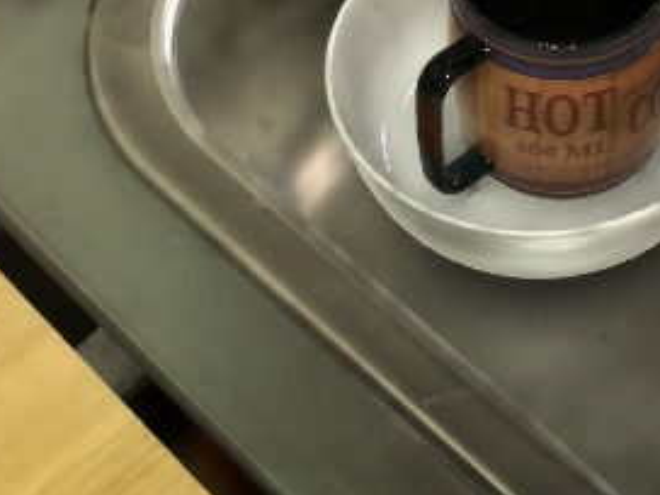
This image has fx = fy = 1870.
Depth reading at the spot at (394,37) in mm?
838 mm.

From this vantage point, how far off is the spot at (151,10) in mm?
713 mm.

how far away is the spot at (503,370) from the camera in this shot
[mm]
773 mm.

Is it more than 2000 mm from the camera to the spot at (144,151)?
No.

Of the spot at (316,270) and the spot at (656,450), which one is farther from the camera?
The spot at (656,450).

